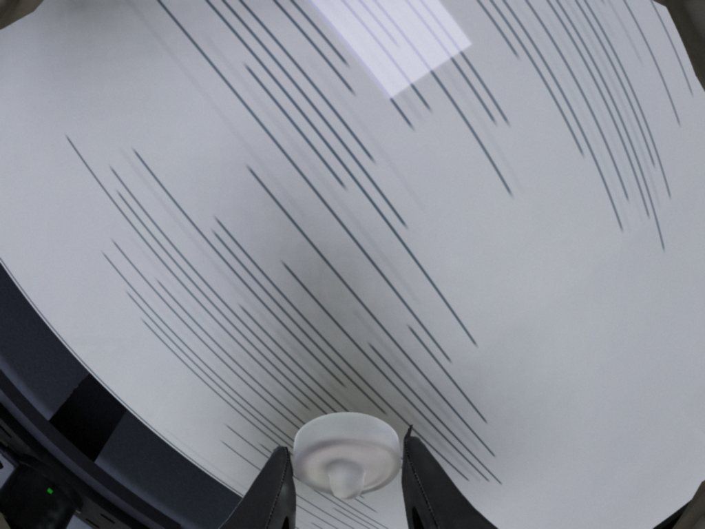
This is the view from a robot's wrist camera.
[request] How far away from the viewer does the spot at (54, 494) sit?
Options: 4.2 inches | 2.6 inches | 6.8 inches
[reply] 6.8 inches
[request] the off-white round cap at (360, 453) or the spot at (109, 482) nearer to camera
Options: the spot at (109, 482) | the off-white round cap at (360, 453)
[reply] the off-white round cap at (360, 453)
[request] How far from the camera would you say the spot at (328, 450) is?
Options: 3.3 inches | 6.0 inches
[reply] 3.3 inches
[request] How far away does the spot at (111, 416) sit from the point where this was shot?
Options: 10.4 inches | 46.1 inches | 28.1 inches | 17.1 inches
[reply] 10.4 inches
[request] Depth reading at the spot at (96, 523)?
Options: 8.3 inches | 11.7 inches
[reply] 8.3 inches
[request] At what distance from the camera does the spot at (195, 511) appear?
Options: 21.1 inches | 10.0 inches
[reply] 21.1 inches
